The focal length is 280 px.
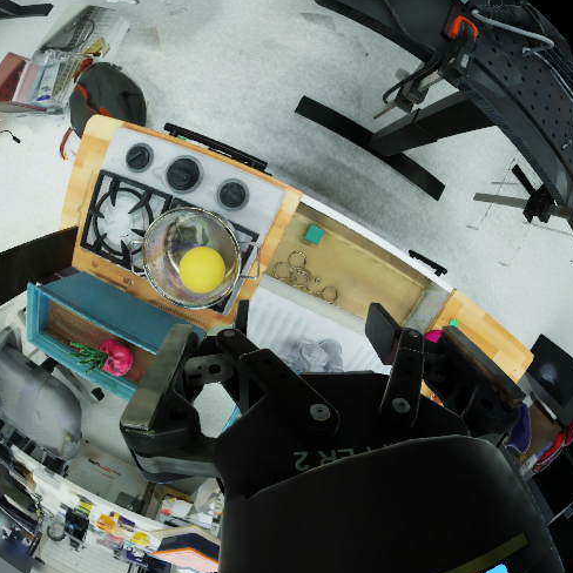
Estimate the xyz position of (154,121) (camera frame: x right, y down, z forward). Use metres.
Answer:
(-0.462, -0.615, 0.819)

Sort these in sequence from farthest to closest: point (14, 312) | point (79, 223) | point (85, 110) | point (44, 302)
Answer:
1. point (14, 312)
2. point (85, 110)
3. point (79, 223)
4. point (44, 302)

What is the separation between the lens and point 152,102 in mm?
793

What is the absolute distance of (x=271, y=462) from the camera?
0.061 meters

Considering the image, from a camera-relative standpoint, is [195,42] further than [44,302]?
Yes

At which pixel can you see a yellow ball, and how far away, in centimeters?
(194, 269), 32.6 centimeters

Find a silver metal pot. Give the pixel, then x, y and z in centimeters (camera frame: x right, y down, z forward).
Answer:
(188, 233), at (-13.7, -7.7, 37.3)

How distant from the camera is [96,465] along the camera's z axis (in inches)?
48.01

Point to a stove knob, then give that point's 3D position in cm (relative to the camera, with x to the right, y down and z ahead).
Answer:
[179, 172], at (-14.4, -16.0, 34.3)

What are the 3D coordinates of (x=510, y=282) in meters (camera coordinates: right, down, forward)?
(1.105, -0.042, 1.076)

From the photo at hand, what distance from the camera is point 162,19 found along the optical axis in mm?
666

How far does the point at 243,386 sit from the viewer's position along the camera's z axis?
0.099 meters

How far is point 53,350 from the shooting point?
11.54 inches

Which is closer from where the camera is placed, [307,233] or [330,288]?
[307,233]

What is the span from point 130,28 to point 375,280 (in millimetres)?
1307

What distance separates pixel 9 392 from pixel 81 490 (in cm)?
48.7

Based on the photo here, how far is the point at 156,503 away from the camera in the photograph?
124.7 cm

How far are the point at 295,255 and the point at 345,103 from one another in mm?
700

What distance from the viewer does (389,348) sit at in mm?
135

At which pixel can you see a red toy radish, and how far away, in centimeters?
[105, 354], 27.9 centimeters

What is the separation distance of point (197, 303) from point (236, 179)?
0.596 feet
